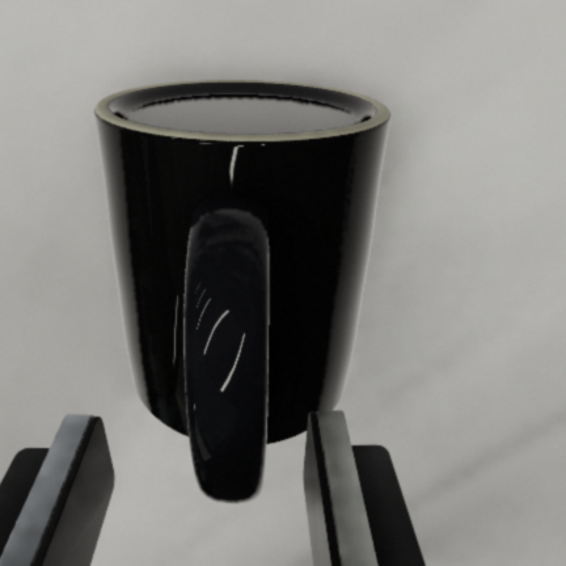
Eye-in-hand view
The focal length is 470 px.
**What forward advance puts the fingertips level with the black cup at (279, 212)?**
3.6 cm

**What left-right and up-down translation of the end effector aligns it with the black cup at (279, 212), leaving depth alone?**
right 1.5 cm, up 3.3 cm

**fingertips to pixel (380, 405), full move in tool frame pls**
right 7.8 cm, down 10.6 cm, forward 11.3 cm

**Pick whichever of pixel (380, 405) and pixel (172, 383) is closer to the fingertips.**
pixel (172, 383)

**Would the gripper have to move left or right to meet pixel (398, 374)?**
right

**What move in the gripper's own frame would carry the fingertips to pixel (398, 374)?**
right 8.4 cm, down 8.4 cm, forward 11.2 cm

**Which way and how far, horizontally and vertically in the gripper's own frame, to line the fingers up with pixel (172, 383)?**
left 1.4 cm, down 2.3 cm

